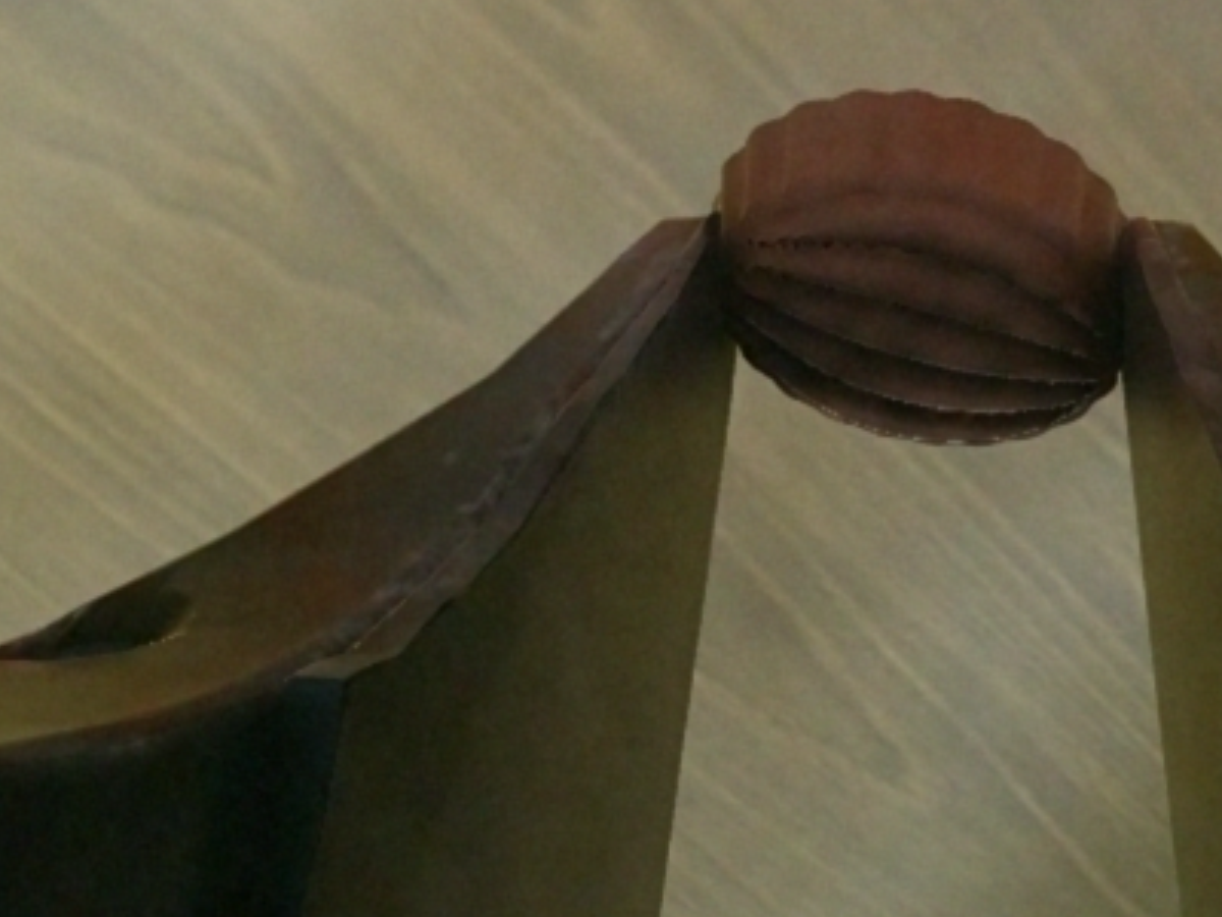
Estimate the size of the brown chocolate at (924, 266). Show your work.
Actual span ~ 3.2 cm
Edge pixels: (721, 258), (1120, 275)
Span in pixels = sqrt((1120 - 721)**2 + (275 - 258)**2) = 399 px
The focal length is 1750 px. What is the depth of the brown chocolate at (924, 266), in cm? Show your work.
Depth = focal length * actual span / span in pixels = 1750 * 3.2 / 399 = 14.0 cm
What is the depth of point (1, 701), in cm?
6.1
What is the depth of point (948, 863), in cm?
36.8
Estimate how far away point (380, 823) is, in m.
0.071
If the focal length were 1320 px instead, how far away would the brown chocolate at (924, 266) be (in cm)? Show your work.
Depth = focal length * actual span / span in pixels = 1320 * 3.2 / 399 = 10.6 cm
